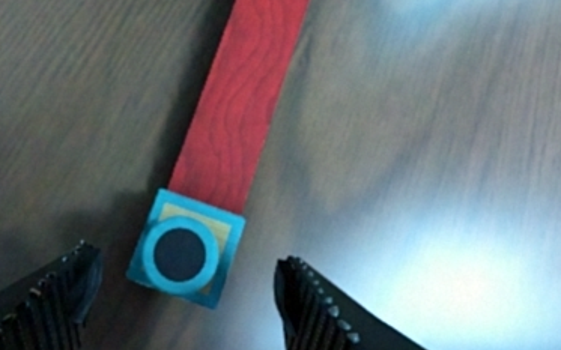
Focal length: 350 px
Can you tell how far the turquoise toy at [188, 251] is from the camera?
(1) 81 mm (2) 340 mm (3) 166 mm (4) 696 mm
(1)
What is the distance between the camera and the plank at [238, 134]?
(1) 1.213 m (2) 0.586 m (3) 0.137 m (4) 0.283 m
(3)
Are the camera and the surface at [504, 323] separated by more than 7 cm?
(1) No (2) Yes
(2)
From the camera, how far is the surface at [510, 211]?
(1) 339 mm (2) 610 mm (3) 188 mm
(3)
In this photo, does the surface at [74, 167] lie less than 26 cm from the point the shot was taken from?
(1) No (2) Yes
(2)
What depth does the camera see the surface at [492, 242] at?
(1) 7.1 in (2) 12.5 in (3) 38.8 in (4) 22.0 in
(1)
